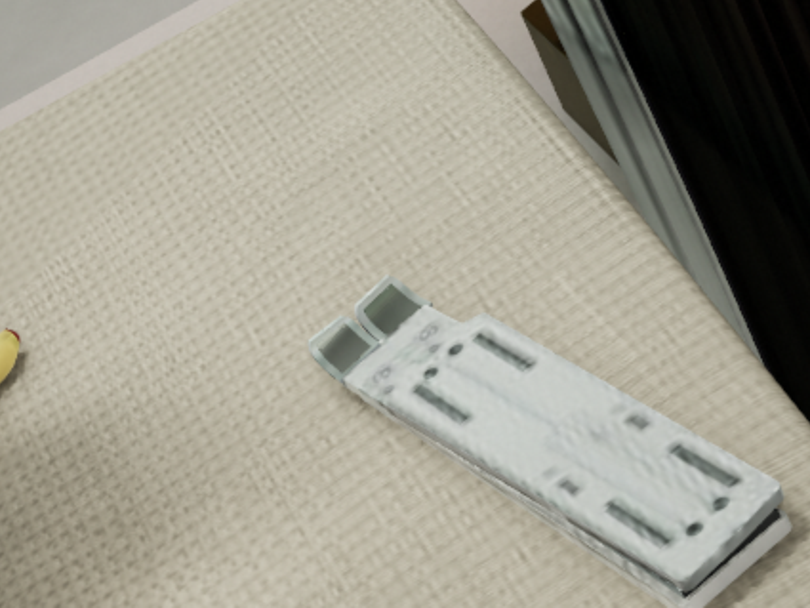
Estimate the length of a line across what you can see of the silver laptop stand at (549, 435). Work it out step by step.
True size ~ 6.6 cm
Endpoints: (507, 499), (591, 373)
Size in the image = sqrt((591 - 507)**2 + (499 - 373)**2) = 151 px
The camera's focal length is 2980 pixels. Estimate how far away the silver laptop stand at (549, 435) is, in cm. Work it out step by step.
Depth = focal length * true size / size in the image = 2980 * 6.6 / 151 = 130.3 cm
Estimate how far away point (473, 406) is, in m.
1.299
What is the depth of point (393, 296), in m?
1.377
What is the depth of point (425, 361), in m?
1.336
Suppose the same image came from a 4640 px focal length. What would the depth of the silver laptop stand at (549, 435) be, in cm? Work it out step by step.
Depth = focal length * true size / size in the image = 4640 * 6.6 / 151 = 202.8 cm
